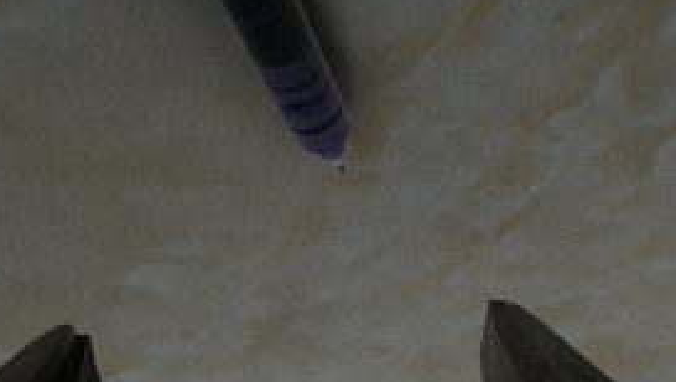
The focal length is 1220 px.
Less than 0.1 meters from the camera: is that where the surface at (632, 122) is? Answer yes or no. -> no
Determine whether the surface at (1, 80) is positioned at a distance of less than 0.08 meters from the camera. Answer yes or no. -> no
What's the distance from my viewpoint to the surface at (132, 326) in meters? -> 0.269
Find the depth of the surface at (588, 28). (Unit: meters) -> 0.194
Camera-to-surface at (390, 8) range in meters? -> 0.183
